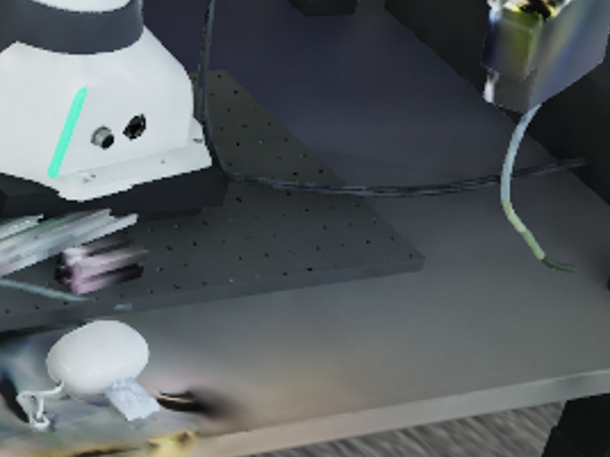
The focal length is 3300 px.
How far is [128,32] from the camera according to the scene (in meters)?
2.470

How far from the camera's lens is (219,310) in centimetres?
250.6

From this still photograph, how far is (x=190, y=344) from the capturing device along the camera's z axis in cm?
245.3

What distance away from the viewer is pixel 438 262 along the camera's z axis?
8.727 feet

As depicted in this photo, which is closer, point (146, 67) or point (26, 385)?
point (26, 385)

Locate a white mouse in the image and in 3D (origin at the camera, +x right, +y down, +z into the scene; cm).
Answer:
(92, 362), at (-15.1, 9.6, 235.0)

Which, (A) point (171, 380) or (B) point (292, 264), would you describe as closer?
(A) point (171, 380)

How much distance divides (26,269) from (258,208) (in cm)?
24.8

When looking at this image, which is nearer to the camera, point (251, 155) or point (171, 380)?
point (171, 380)

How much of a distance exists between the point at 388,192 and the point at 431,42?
338mm

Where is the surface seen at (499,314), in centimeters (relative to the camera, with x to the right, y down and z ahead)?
(15.4, 6.9, 261.4)

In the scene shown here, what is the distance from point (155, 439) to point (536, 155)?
656mm

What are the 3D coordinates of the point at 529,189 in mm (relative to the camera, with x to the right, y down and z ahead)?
(191, -33, 2812)

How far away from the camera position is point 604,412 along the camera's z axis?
3.262 metres

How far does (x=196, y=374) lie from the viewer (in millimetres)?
2420

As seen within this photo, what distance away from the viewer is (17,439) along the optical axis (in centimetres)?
228.5

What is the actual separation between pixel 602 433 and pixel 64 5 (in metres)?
1.031

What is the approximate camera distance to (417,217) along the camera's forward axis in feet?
8.913
